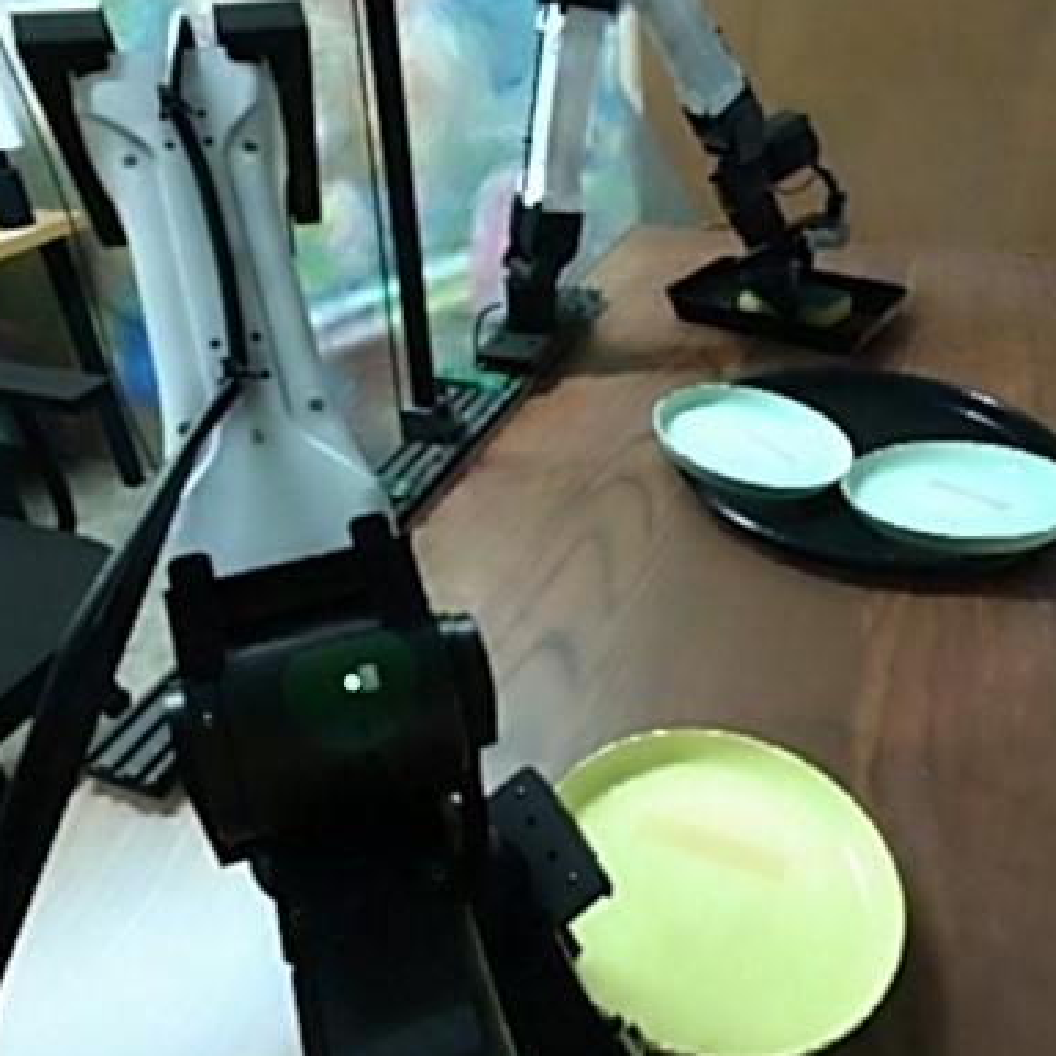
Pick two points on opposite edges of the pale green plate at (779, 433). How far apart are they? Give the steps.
Real size: about 18.7 cm
Opposite edges: (654, 410), (843, 473)
Size in the image = sqrt((843 - 654)^2 + (473 - 410)^2) = 199 px
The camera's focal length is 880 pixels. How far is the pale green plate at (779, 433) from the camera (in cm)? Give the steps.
Distance from the camera = focal length * real size / size in the image = 880 * 18.7 / 199 = 82.7 cm
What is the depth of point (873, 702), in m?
0.594
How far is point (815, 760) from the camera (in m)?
0.556
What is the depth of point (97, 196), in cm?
33.5
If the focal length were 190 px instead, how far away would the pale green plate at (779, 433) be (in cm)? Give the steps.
Distance from the camera = focal length * real size / size in the image = 190 * 18.7 / 199 = 17.9 cm
